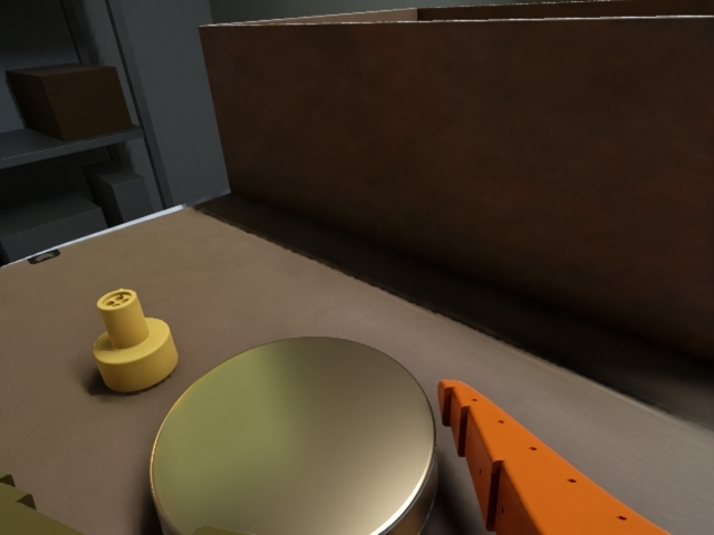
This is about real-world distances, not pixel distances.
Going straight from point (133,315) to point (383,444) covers 0.09 m.
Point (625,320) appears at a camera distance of 0.17 m.
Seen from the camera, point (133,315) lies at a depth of 0.15 m.
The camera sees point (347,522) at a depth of 0.10 m.
